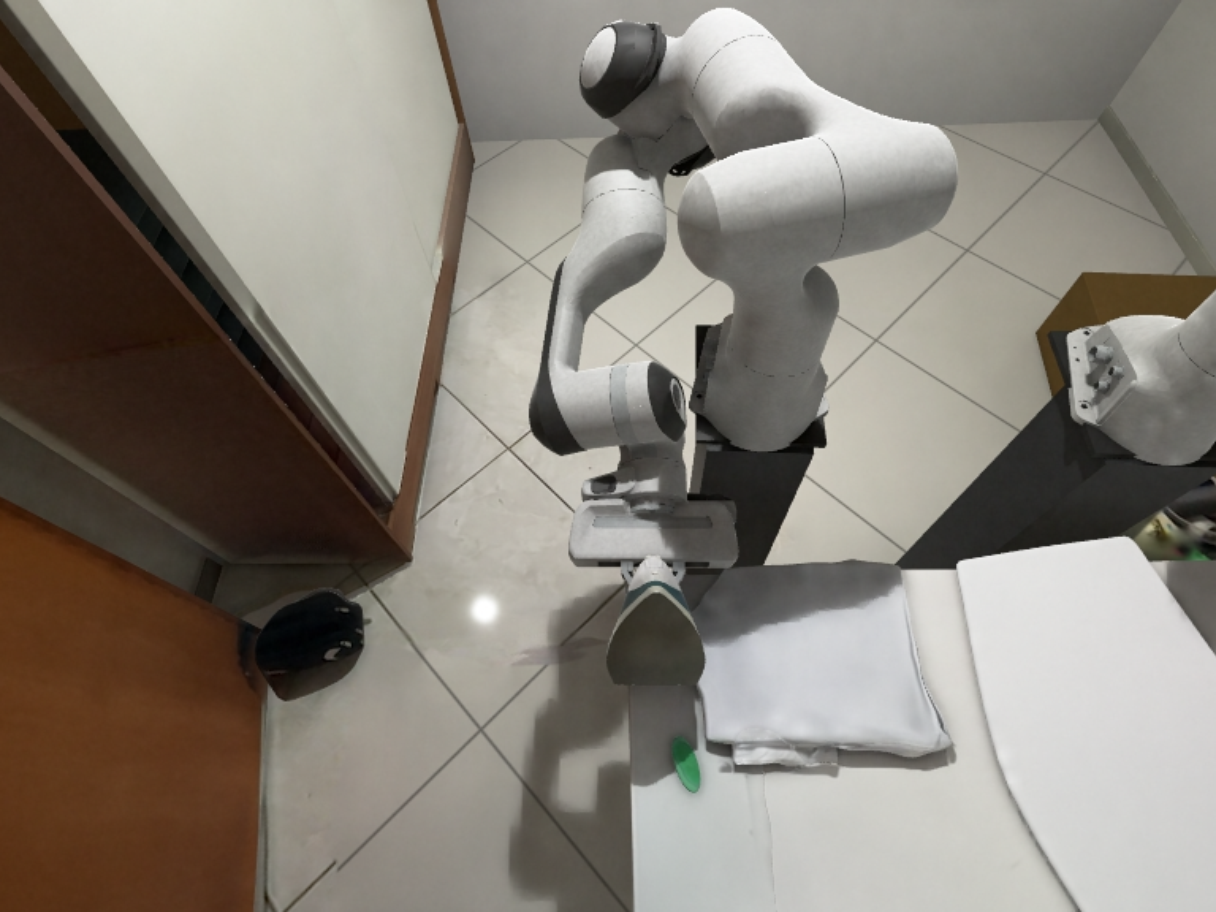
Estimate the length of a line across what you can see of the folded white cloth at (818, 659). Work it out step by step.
Actual span ≈ 23.7 cm
Opposite edges: (811, 562), (827, 761)
Span in the image = √((827 − 811)² + (761 − 562)²) = 200 px
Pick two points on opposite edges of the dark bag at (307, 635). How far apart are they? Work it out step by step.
Actual span ≈ 23.3 cm
Opposite edges: (291, 603), (333, 683)
Span in the image = √((333 − 291)² + (683 − 603)²) = 90 px
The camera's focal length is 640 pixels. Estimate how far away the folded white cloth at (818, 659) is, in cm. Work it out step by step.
Depth = focal length × actual span / span in the image = 640 × 23.7 / 200 = 75.8 cm
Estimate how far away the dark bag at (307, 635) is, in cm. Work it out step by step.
Depth = focal length × actual span / span in the image = 640 × 23.3 / 90 = 165.7 cm
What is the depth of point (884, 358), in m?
2.136
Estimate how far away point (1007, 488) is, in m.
1.027
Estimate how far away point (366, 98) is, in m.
1.584
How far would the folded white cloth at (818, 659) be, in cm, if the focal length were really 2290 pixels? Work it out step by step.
Depth = focal length × actual span / span in the image = 2290 × 23.7 / 200 = 271.4 cm
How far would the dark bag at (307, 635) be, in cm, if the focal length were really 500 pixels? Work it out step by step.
Depth = focal length × actual span / span in the image = 500 × 23.3 / 90 = 129.4 cm
